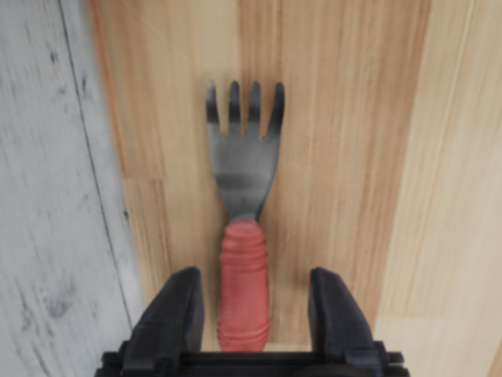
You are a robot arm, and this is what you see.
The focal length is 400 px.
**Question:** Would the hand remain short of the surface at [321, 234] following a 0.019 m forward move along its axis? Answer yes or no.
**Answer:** No.

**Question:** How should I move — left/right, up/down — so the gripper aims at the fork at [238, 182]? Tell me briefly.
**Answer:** Just 0.006 m left and 0.045 m up.

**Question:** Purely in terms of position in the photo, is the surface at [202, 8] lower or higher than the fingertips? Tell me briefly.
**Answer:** The surface at [202, 8] is higher in the photo.

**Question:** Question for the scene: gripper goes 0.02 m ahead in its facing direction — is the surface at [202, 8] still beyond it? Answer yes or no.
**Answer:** No.

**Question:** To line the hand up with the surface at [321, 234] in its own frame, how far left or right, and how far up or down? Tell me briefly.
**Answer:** Move the gripper 0.027 m right and 0.021 m up.

